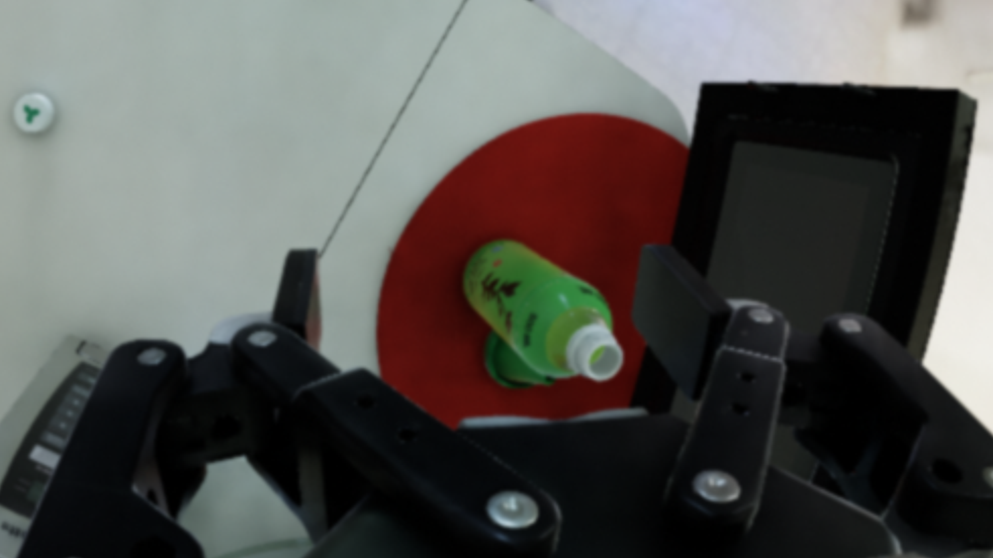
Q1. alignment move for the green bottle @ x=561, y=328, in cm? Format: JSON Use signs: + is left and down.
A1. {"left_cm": -9.1, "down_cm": 14.4}

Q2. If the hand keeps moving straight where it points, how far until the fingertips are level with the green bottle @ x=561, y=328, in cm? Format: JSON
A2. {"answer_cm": 20.5}

